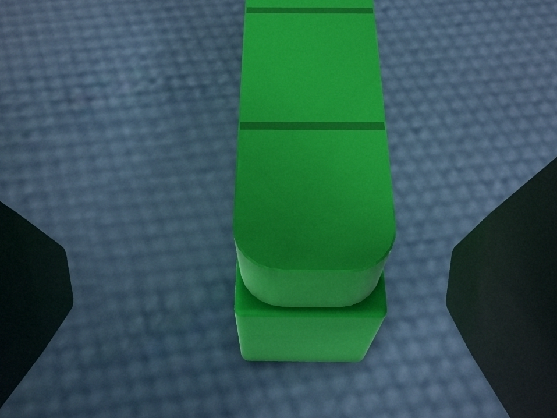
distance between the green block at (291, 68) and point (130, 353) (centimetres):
8.5
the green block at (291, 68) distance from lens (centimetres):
11.7
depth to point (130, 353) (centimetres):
14.6
